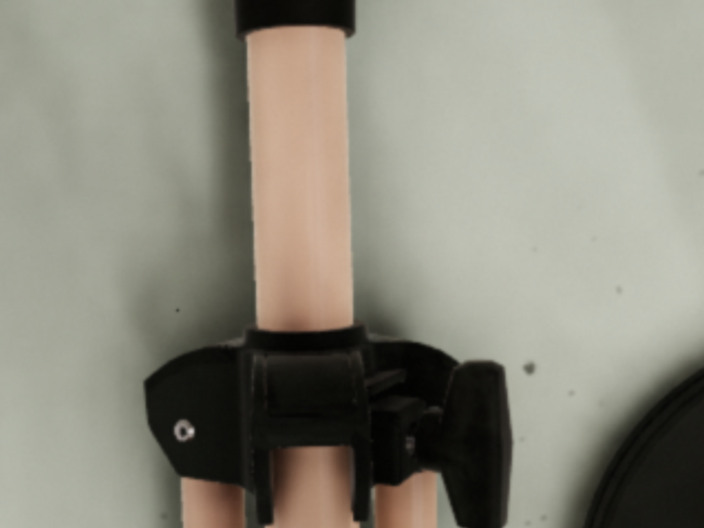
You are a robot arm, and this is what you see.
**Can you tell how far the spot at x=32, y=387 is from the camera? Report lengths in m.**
around 0.204 meters

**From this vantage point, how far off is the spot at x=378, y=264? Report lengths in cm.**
around 20.6 centimeters

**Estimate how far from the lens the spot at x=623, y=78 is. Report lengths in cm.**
around 20.5 centimeters

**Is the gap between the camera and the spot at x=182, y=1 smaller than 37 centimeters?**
yes

